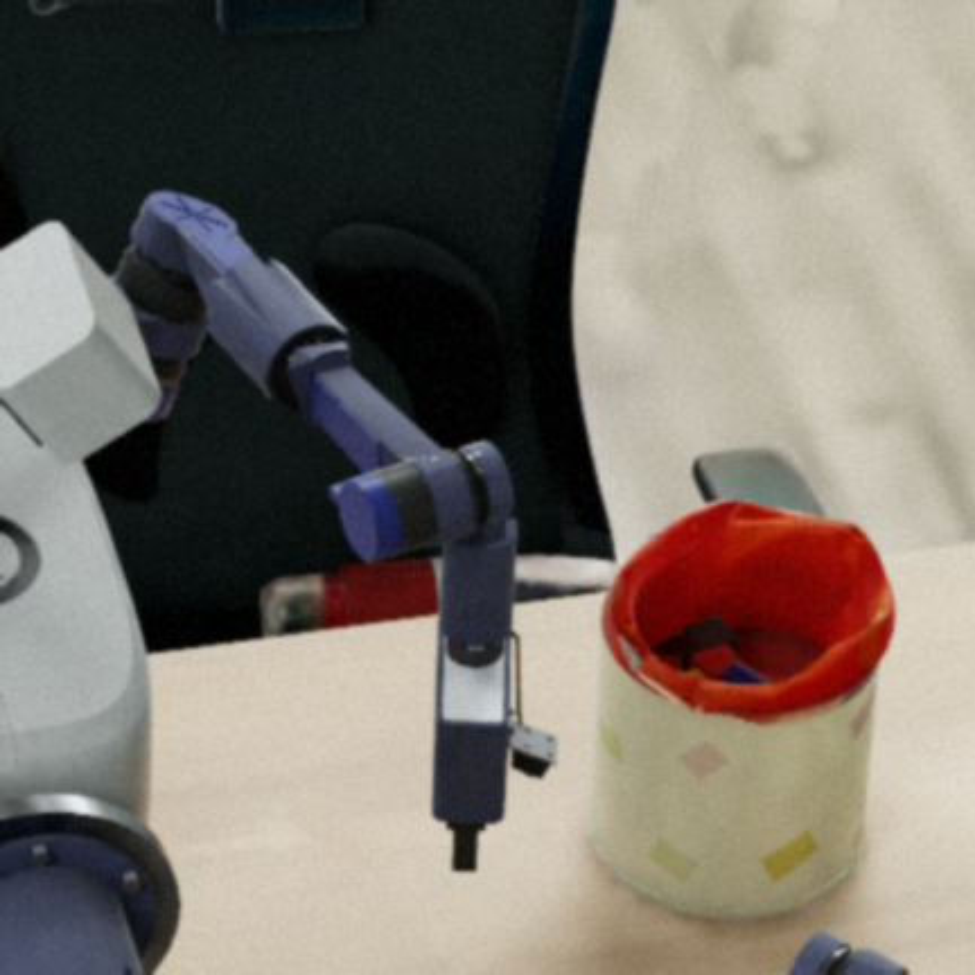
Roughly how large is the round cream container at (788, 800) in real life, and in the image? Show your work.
Actual size ≈ 27.9 cm
Edge pixels: (707, 916), (763, 505)
Size in the image = √((763 - 707)² + (916 - 505)²) = 415 px
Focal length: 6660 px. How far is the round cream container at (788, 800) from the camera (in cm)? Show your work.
Depth = focal length × actual size / size in the image = 6660 × 27.9 / 415 = 447.7 cm
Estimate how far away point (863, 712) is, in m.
4.446
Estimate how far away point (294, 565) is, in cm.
516.2
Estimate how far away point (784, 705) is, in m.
4.370
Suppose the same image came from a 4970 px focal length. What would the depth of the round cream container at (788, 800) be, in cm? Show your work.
Depth = focal length × actual size / size in the image = 4970 × 27.9 / 415 = 334.1 cm
